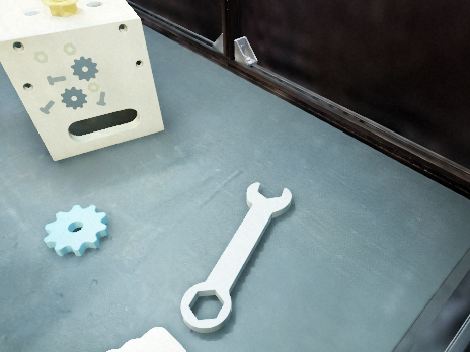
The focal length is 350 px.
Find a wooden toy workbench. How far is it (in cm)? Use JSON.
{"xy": [49, 58], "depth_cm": 32.0}
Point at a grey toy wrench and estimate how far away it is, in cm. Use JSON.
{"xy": [248, 243], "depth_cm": 30.8}
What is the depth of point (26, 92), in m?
0.329
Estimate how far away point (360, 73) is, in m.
0.406
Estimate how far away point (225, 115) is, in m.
0.454
